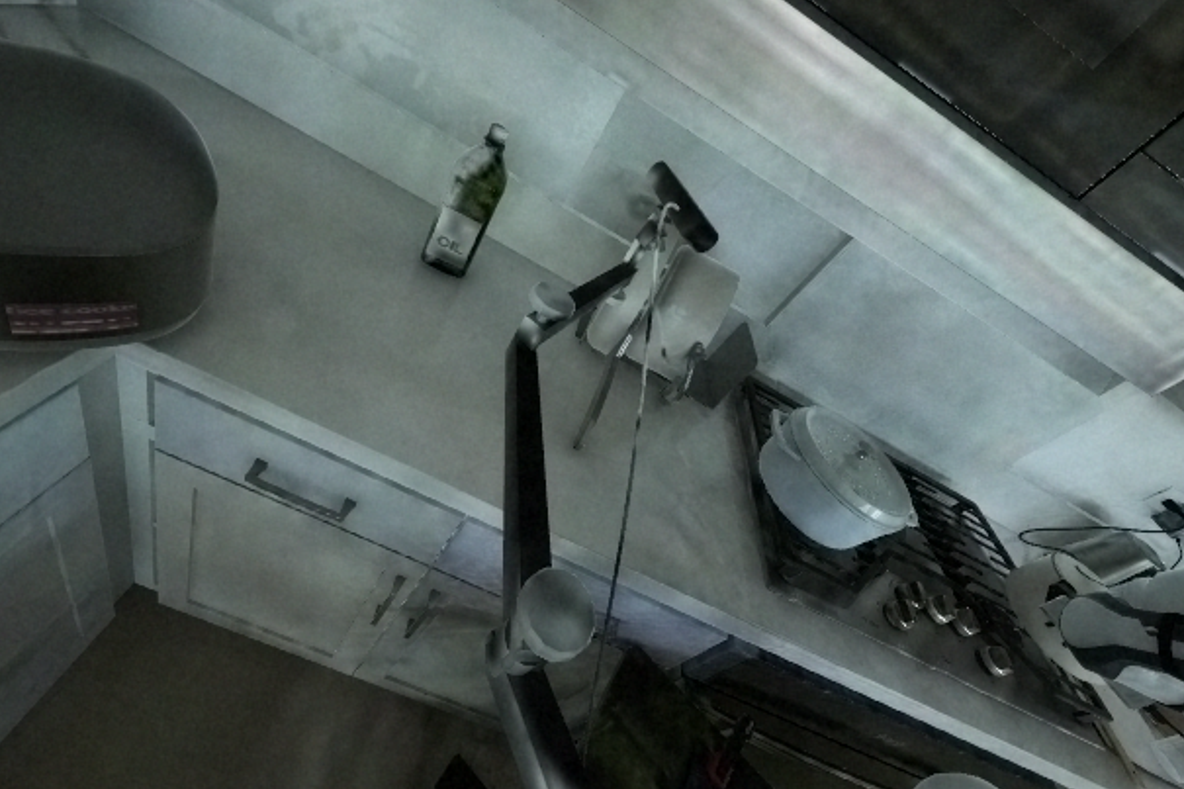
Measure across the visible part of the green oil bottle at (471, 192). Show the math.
Actual size ≈ 25.5 cm
Edges: (436, 269), (494, 145)
Size in the image = √((494 − 436)² + (269 − 145)²) = 137 px
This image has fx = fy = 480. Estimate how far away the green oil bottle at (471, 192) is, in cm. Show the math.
Depth = focal length × actual size ÷ size in the image = 480 × 25.5 ÷ 137 = 89.3 cm
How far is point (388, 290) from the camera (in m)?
0.81
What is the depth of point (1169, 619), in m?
0.52
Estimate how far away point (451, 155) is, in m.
1.01
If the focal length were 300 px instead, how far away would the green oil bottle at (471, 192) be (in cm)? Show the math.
Depth = focal length × actual size ÷ size in the image = 300 × 25.5 ÷ 137 = 55.8 cm
